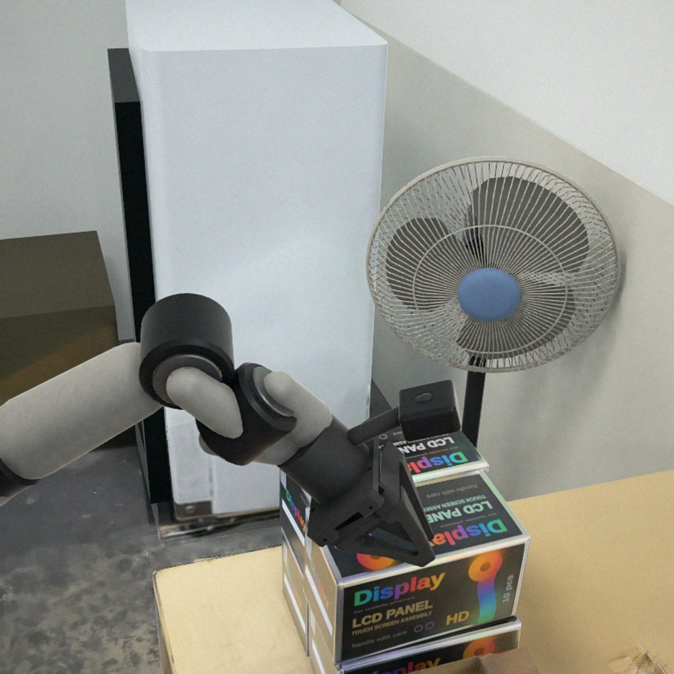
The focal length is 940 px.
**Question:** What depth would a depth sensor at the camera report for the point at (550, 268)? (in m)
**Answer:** 1.50 m.

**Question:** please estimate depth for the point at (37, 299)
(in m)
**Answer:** 2.39 m.

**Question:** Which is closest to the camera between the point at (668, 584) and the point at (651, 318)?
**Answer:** The point at (668, 584).

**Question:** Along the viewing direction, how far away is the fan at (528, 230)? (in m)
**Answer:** 1.54 m.

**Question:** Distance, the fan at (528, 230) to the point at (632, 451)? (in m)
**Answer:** 0.42 m.

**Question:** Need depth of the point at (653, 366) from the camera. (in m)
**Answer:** 1.52 m.

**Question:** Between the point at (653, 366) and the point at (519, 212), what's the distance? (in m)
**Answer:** 0.33 m.

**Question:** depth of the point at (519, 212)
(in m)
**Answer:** 1.53 m.

